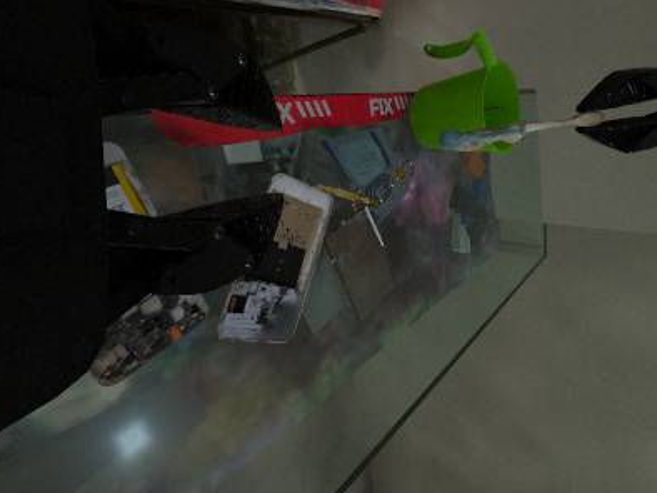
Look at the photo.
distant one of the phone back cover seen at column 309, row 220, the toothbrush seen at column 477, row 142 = phone back cover
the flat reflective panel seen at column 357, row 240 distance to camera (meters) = 0.438
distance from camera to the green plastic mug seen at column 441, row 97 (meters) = 0.410
